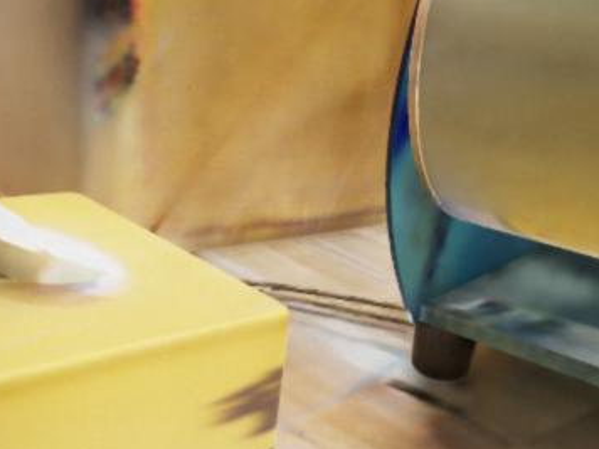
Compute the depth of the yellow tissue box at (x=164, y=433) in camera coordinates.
22.1 cm
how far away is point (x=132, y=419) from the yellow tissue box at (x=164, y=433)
1.3 cm
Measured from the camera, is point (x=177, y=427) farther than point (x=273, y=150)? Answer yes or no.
no
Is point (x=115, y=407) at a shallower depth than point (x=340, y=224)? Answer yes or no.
yes
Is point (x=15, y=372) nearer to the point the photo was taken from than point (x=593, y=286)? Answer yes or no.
yes
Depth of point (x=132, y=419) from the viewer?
21.2 cm
